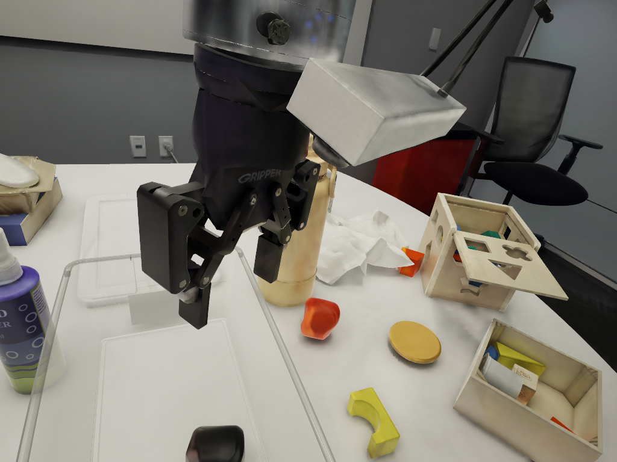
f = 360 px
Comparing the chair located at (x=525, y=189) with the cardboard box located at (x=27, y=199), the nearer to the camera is the cardboard box.
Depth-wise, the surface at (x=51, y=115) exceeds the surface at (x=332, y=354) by 112.9cm.
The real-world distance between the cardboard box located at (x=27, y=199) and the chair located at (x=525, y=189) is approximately 197.8cm.
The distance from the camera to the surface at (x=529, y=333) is 58.6cm.
